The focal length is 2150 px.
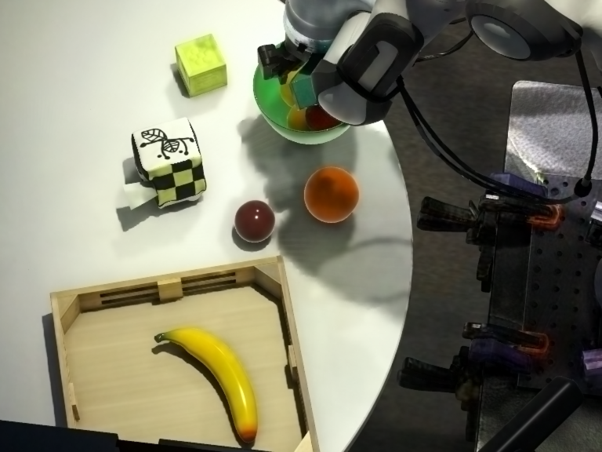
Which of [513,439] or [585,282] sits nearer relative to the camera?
[513,439]

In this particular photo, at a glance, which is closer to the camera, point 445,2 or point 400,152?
point 445,2

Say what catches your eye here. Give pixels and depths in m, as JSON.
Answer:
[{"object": "banana", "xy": [223, 364], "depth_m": 2.679}, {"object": "light green cube", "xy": [197, 60], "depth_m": 2.878}, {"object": "dark plum", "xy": [248, 216], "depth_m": 2.767}, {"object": "orange fruit", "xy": [342, 198], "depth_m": 2.765}]

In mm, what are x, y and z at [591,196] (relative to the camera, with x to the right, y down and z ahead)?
(376, -38, 2778)

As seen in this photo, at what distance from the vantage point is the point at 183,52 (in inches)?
113.59

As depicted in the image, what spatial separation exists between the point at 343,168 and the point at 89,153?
0.341m

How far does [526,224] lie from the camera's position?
9.104ft

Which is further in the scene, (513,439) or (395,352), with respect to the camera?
(395,352)

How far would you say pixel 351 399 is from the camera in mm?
2702

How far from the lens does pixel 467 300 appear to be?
3.592 metres

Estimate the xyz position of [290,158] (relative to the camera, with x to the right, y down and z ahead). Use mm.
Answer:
(-14, -91, 2866)

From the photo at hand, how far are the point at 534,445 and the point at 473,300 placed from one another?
5.235ft

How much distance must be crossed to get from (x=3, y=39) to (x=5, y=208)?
26.5cm

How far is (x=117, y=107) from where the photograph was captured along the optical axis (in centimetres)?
290.8

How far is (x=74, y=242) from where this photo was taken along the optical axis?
2812 mm

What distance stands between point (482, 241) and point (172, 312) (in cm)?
42.4

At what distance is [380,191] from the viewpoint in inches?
111.83

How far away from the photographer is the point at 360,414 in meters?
2.691
